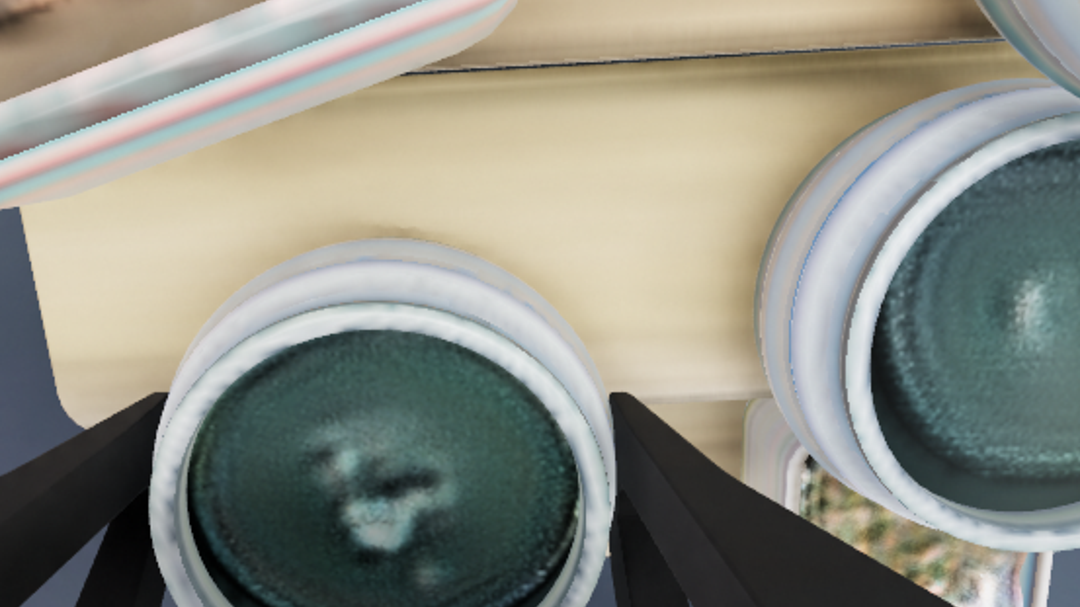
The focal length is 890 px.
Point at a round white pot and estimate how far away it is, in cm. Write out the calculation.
Pixel: (346, 541)
Edge pixels: (154, 450), (615, 501)
Span in pixels = √((615 - 154)² + (501 - 450)²) = 464 px
Physical span ≈ 5.6 cm
Depth = focal length · physical span / span in pixels = 890 · 5.6 / 464 = 10.7 cm
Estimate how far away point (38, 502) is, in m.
0.090
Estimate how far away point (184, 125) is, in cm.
5.9
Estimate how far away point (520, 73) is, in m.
0.135
